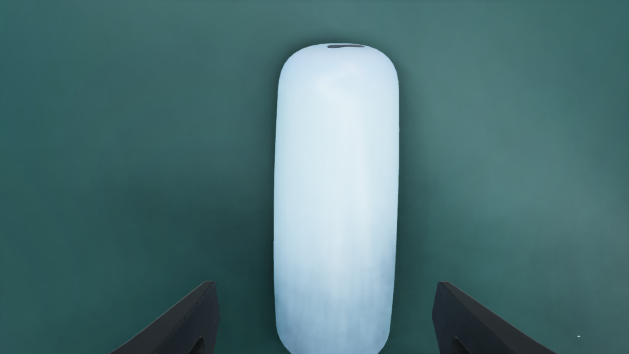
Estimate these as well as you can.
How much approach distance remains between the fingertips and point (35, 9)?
0.025 m.

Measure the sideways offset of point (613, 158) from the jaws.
Right by 0.109 m.

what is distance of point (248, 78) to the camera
0.105 m.

